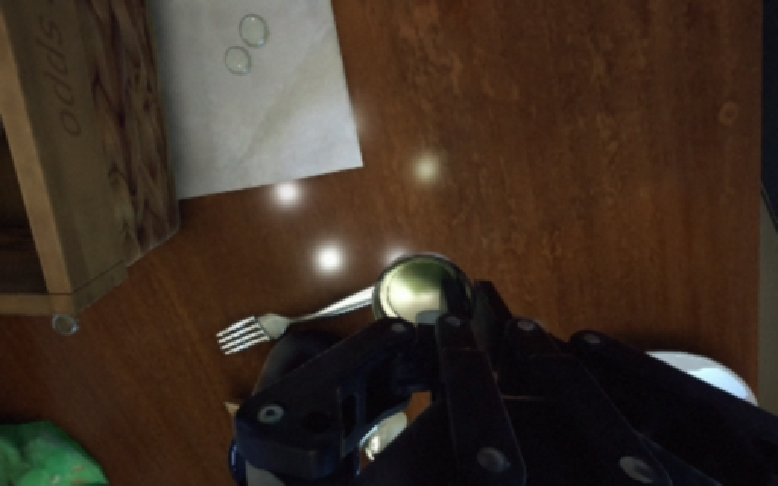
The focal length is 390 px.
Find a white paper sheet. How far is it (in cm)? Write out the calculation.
Position in the image: (224, 119)
Endpoints: (164, 100), (344, 70)
Size in pixels = √((344 - 164)² + (100 - 70)²) = 182 px
True size ≈ 12.3 cm
Distance from the camera = focal length × true size / size in pixels = 390 × 12.3 / 182 = 26.4 cm
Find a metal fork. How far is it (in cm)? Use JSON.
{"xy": [268, 327], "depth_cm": 31.4}
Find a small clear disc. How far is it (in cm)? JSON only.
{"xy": [257, 37], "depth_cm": 24.1}
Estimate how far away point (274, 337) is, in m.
0.32
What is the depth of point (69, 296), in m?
0.17
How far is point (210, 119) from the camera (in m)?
0.26
